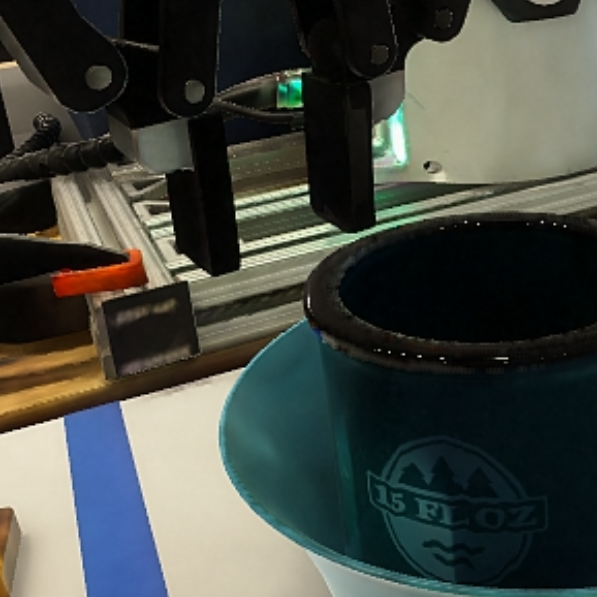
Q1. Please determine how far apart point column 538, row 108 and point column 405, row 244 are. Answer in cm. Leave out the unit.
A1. 23.2

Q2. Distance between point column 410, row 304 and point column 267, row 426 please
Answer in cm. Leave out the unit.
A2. 5.9

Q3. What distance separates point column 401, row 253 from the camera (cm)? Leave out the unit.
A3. 30.0

